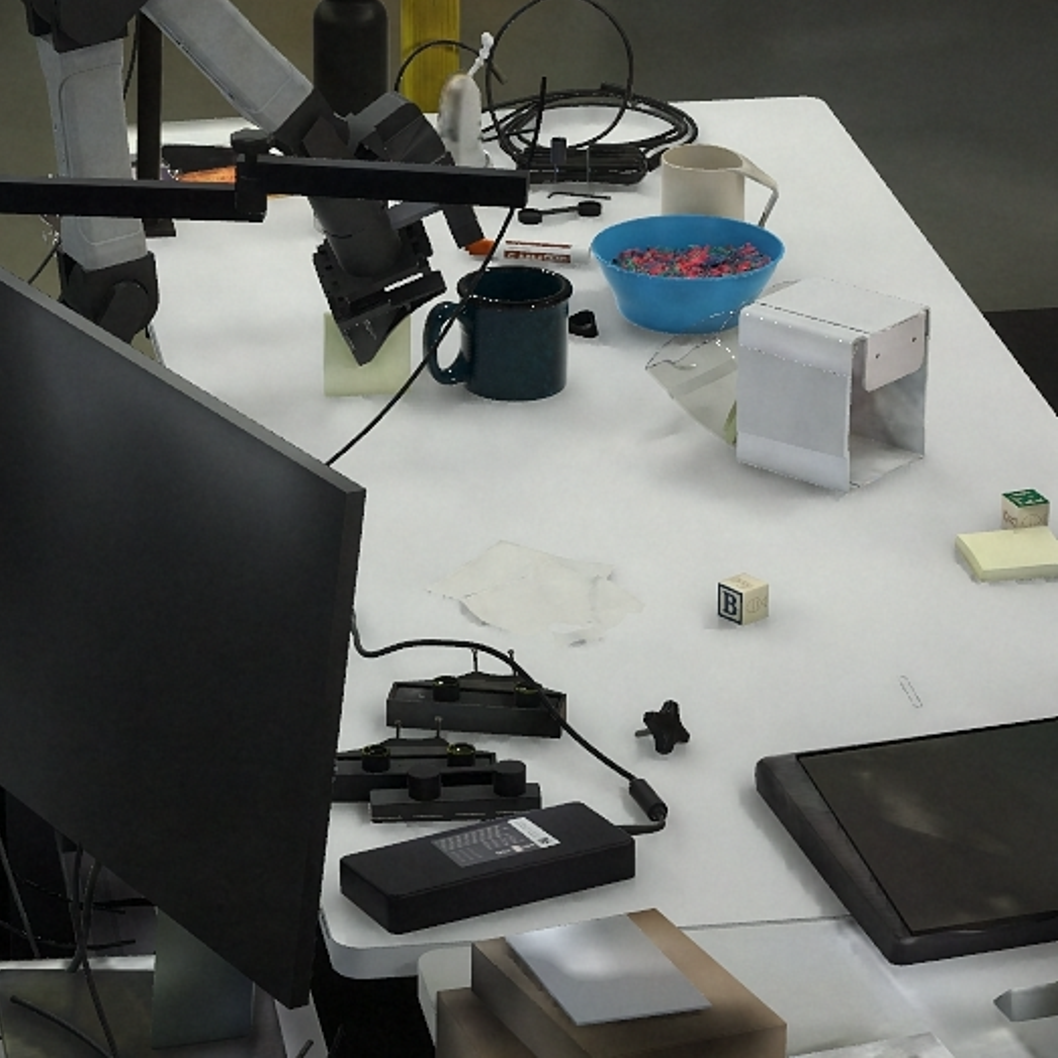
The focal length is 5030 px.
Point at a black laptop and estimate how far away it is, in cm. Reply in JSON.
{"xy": [876, 834], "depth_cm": 355.9}
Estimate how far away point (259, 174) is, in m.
3.69
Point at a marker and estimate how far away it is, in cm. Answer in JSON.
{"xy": [577, 253], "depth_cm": 474.7}
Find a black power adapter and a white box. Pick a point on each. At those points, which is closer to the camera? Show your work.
Black power adapter: at (492, 883), depth ≈ 350.0 cm
White box: at (796, 411), depth ≈ 423.1 cm
Compare the depths: 350.0 < 423.1
Answer: black power adapter
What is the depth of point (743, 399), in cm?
426.5
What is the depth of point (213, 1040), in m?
3.32
